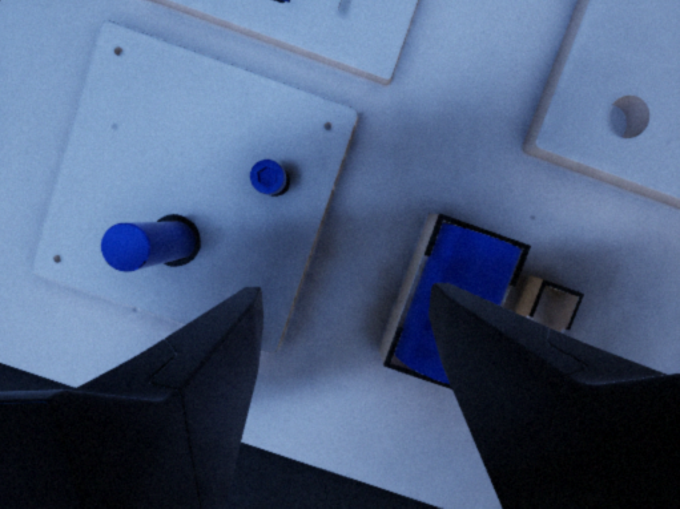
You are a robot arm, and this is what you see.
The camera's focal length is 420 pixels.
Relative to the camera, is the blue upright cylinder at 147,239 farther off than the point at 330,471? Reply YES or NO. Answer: NO
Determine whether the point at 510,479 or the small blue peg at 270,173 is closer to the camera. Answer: the point at 510,479
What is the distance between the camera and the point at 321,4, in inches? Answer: 6.6 in
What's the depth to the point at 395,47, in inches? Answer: 6.7 in
